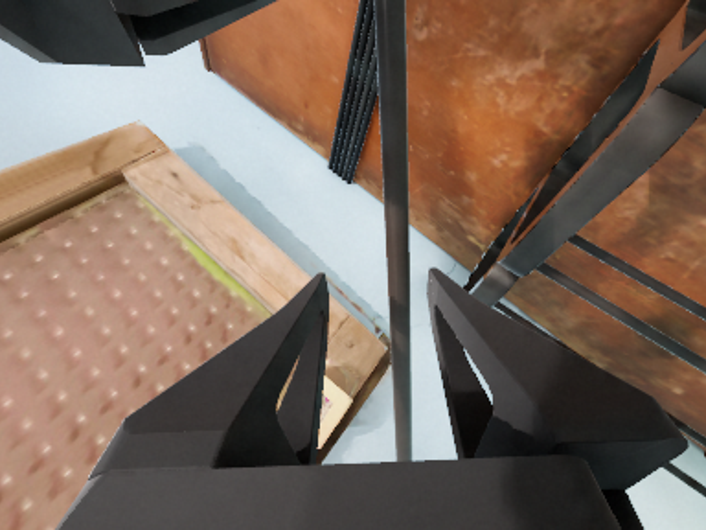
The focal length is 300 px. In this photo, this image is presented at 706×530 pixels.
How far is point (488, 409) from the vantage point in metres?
0.089

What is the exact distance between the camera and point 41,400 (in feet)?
1.034

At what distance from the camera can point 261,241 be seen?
0.423 metres

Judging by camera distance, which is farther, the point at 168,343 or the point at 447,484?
the point at 168,343

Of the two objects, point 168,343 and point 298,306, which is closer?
point 298,306

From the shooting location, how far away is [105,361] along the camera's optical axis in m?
0.341

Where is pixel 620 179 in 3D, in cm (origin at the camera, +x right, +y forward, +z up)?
(14.2, 14.7, 4.5)

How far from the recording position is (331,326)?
1.282 ft

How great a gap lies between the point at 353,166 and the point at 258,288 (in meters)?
0.282

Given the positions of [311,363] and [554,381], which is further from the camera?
[311,363]

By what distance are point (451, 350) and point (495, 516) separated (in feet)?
0.218

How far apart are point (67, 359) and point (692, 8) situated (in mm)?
619

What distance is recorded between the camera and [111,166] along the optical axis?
0.422m

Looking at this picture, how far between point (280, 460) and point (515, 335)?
0.058 m

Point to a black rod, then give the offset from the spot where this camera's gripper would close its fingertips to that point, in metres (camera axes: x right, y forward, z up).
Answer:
(394, 208), offset (0.006, -0.006, 0.028)

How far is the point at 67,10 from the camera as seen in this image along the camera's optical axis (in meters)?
0.069

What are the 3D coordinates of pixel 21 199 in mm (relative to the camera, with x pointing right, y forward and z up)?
(-385, 377, 76)

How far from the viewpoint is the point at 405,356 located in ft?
0.458
